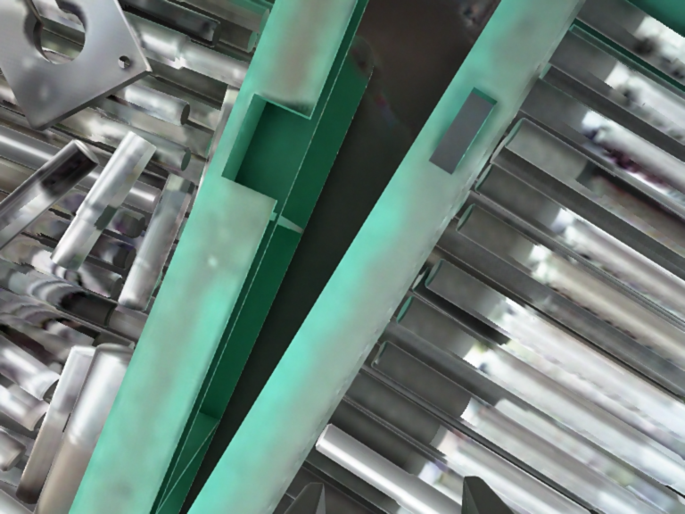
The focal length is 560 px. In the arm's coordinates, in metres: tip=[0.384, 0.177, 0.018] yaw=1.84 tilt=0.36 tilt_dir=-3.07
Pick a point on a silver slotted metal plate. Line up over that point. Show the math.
Silver slotted metal plate: pixel (67, 93)
Going straight down, the gripper lands at: (368, 396)
Error right in the picture ≈ -0.105 m
Error up in the picture ≈ 0.105 m
Picture right, in the arm's axes = (cos(yaw), sin(yaw)) = (cos(1.84), sin(1.84)) = (-0.266, 0.964)
Picture up, in the arm's axes = (-sin(yaw), cos(yaw)) = (-0.964, -0.266)
Move = error right × picture right + error up × picture up = -0.105 × (-0.266, 0.964) + 0.105 × (-0.964, -0.266) = (-0.073, -0.129) m
Target = tip + move = (0.384, 0.177) + (-0.073, -0.129) = (0.311, 0.048) m
Length of the move = √((-0.073)² + (-0.129)²) = 0.148 m
Lined up before the move (within 0.02 m)? 0.148 ≥ 0.02, so no
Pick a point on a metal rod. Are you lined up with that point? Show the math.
Metal rod: pixel (401, 487)
Going straight down, the gripper lands at: (368, 396)
Error right in the picture ≈ 0.011 m
Error up in the picture ≈ -0.029 m
Picture right, in the arm's axes = (cos(yaw), sin(yaw)) = (cos(1.84), sin(1.84)) = (-0.266, 0.964)
Picture up, in the arm's axes = (-sin(yaw), cos(yaw)) = (-0.964, -0.266)
Move = error right × picture right + error up × picture up = 0.011 × (-0.266, 0.964) + (-0.029) × (-0.964, -0.266) = (0.025, 0.018) m
Target = tip + move = (0.384, 0.177) + (0.025, 0.018) = (0.409, 0.195) m
Length of the move = √(0.025² + 0.018²) = 0.031 m
Lined up (within 0.02 m)? 0.031 ≥ 0.02, so no
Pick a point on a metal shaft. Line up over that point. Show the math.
Metal shaft: pixel (644, 102)
Going straight down, the gripper lands at: (368, 396)
Error right in the picture ≈ 0.083 m
Error up in the picture ≈ 0.095 m
Picture right, in the arm's axes = (cos(yaw), sin(yaw)) = (cos(1.84), sin(1.84)) = (-0.266, 0.964)
Picture up, in the arm's axes = (-sin(yaw), cos(yaw)) = (-0.964, -0.266)
Move = error right × picture right + error up × picture up = 0.083 × (-0.266, 0.964) + 0.095 × (-0.964, -0.266) = (-0.114, 0.055) m
Target = tip + move = (0.384, 0.177) + (-0.114, 0.055) = (0.270, 0.232) m
Length of the move = √((-0.114)² + 0.055²) = 0.127 m
Lined up before the move (within 0.02 m)? 0.127 ≥ 0.02, so no
